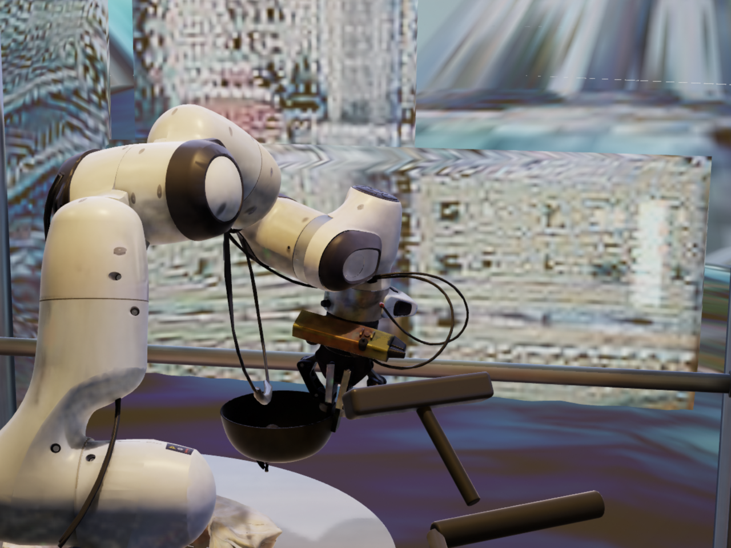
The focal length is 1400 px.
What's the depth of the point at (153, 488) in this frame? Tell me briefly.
1.37 meters, roughly.
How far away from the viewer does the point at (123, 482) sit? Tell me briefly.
The depth is 1.37 meters.
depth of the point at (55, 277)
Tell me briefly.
Its depth is about 1.39 meters.
